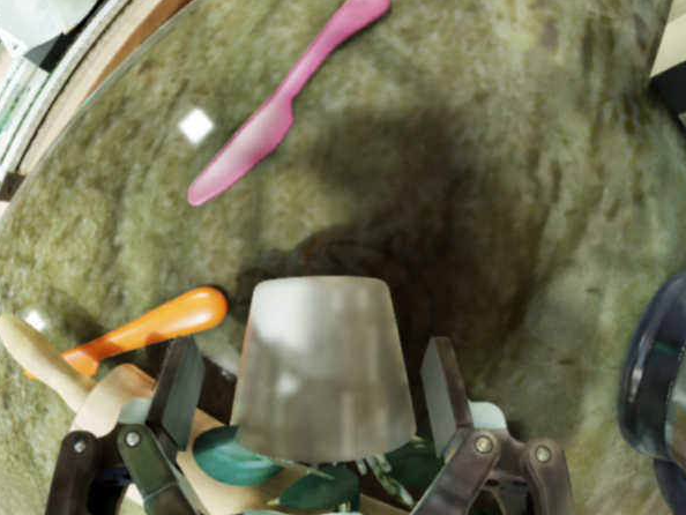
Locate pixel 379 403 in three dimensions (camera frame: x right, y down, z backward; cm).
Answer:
(1.3, 5.2, -12.3)

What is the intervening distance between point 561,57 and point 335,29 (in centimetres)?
15.3

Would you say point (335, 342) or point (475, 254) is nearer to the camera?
point (335, 342)

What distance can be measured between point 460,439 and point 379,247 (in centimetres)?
11.3

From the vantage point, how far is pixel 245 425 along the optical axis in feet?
0.406

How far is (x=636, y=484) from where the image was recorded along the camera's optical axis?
0.206 m

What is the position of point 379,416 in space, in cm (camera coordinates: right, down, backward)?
(1.3, 5.6, -12.1)

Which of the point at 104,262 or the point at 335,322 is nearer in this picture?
the point at 335,322

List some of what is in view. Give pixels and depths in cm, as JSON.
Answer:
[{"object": "orange knife", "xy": [201, 314], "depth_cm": 17.9}, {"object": "pink knife", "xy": [274, 131], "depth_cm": 18.3}]

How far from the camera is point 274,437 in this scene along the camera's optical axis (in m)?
0.115

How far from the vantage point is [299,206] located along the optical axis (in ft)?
0.616

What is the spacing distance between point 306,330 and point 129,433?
0.068 m

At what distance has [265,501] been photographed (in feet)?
0.450

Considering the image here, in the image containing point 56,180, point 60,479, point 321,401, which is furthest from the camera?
point 56,180

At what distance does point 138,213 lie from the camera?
184mm

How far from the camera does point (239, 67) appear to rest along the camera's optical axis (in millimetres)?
184

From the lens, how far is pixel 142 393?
0.148m

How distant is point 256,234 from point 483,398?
0.527 ft
